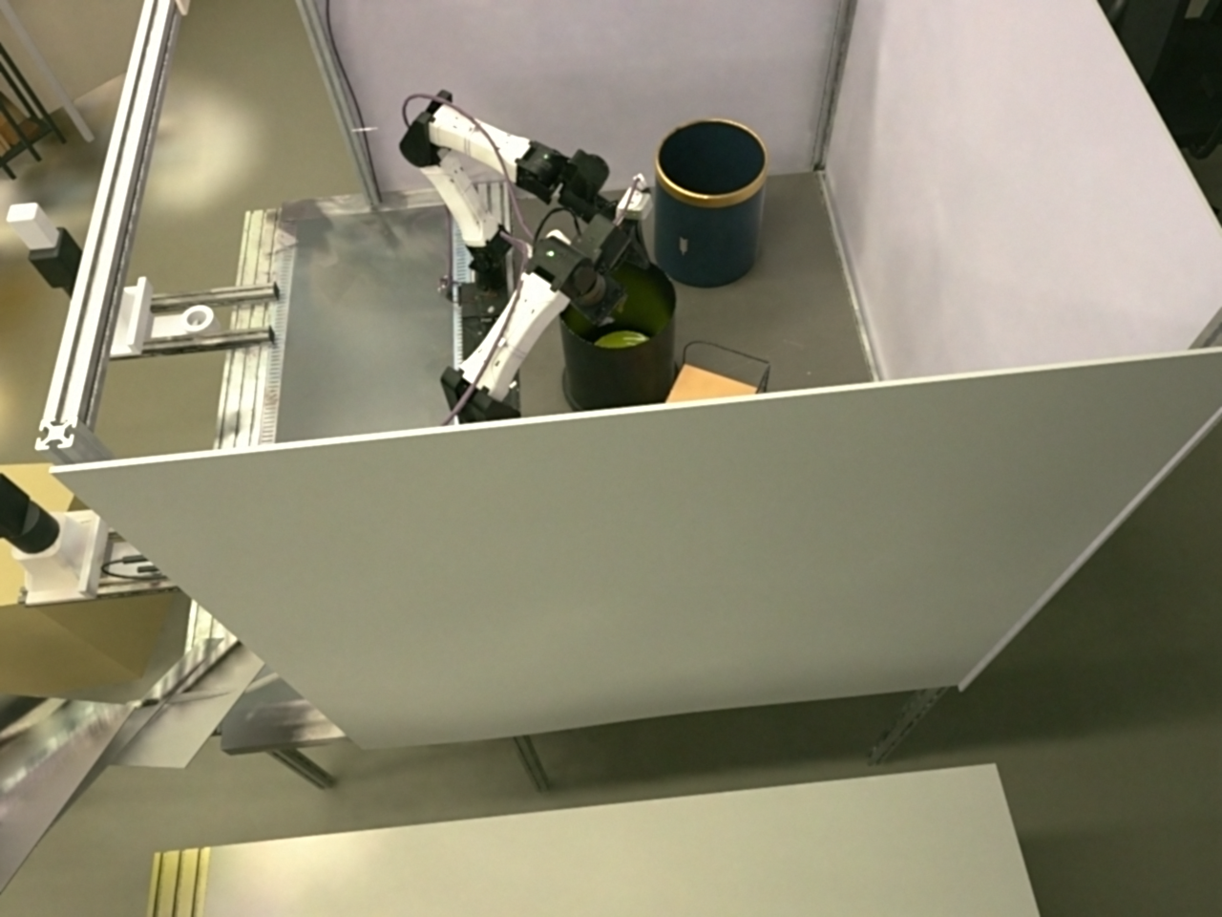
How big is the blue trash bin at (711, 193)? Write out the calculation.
Real size ≈ 34.2 cm
Edges: (709, 288), (712, 118)
Apparent size = √((712 - 709)² + (288 - 118)²) = 170 px
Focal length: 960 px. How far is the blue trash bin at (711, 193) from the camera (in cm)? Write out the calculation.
Depth = focal length · real size / apparent size = 960 · 34.2 / 170 = 193.1 cm
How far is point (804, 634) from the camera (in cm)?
137.2
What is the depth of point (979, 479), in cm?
99.4
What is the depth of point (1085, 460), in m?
0.980
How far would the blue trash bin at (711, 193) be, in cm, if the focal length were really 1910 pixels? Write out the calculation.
Depth = focal length · real size / apparent size = 1910 · 34.2 / 170 = 384.2 cm
